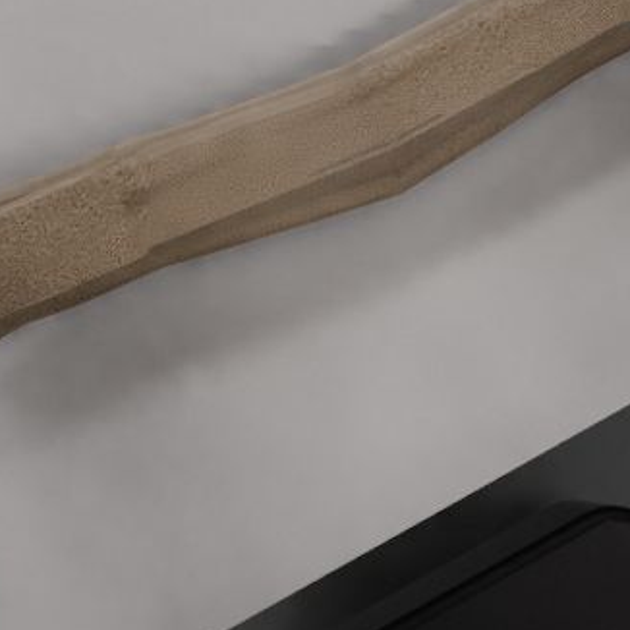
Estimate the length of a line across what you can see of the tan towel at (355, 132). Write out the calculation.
Physical size ~ 11.1 cm
Endpoints: (328, 69), (384, 198)
Apparent size = sqrt((384 - 328)**2 + (198 - 69)**2) = 141 px
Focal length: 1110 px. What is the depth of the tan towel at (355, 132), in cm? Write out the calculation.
Distance from the camera = focal length * physical size / apparent size = 1110 * 11.1 / 141 = 87.4 cm
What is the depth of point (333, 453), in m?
0.909
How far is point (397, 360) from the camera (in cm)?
91.9
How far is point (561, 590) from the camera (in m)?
1.349
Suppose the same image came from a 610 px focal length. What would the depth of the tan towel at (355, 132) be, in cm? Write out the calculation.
Distance from the camera = focal length * physical size / apparent size = 610 * 11.1 / 141 = 48.0 cm
